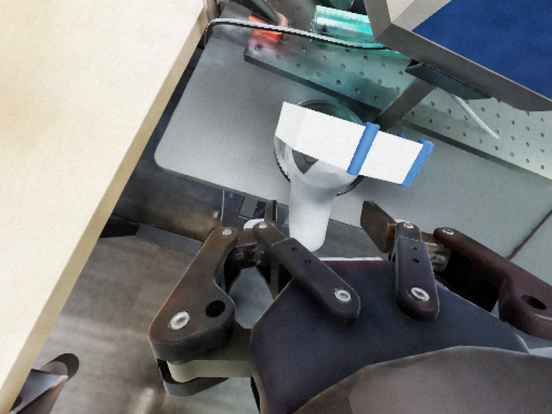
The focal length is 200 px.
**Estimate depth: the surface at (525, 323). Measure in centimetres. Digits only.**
6.6

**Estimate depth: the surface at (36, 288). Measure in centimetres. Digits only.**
19.2

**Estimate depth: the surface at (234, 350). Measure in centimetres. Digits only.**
6.6

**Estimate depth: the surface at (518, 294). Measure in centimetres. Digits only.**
7.0

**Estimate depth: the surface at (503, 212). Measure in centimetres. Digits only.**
25.1

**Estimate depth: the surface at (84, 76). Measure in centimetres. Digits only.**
21.1

